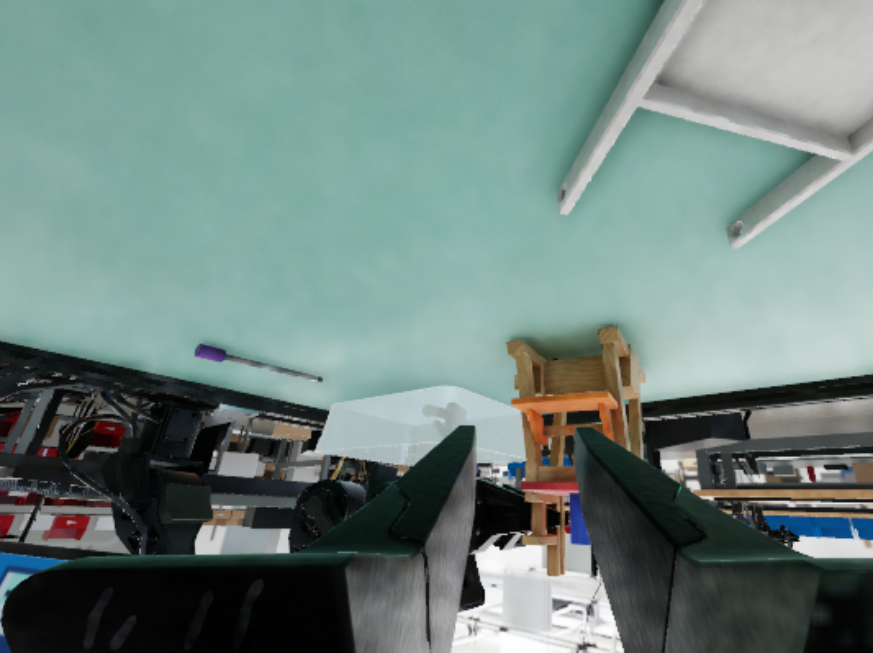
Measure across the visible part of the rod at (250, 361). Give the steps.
Real size ≈ 12.7 cm
Edge pixels: (195, 349), (322, 378)
Size in pixels = sqrt((322 - 195)^2 + (378 - 349)^2) = 130 px
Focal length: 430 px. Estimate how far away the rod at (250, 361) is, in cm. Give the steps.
Depth = focal length * real size / size in pixels = 430 * 12.7 / 130 = 42.0 cm
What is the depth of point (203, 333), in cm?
37.6
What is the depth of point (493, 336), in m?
0.357
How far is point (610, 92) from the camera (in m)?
0.148
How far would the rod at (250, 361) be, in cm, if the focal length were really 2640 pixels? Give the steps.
Depth = focal length * real size / size in pixels = 2640 * 12.7 / 130 = 257.9 cm
